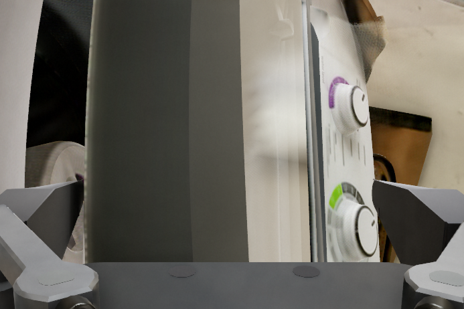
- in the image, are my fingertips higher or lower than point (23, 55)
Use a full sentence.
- The fingertips are lower in the image.
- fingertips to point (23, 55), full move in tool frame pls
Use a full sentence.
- The hand-frame displacement from the fingertips to point (23, 55) is 7.9 cm to the left, 3.5 cm up and 5.7 cm forward.
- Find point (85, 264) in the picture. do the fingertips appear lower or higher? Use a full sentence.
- In the picture, the fingertips appear higher than point (85, 264).
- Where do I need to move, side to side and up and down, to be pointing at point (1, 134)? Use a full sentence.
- The lateral and vertical move bringing the gripper in line with point (1, 134) is 8.1 cm to the left and 0.8 cm up.
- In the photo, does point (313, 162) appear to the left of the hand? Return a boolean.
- False
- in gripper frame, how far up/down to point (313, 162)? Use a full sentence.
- The TCP, moving up or down in the gripper's own frame to center on point (313, 162), needs to go 7.5 cm down.
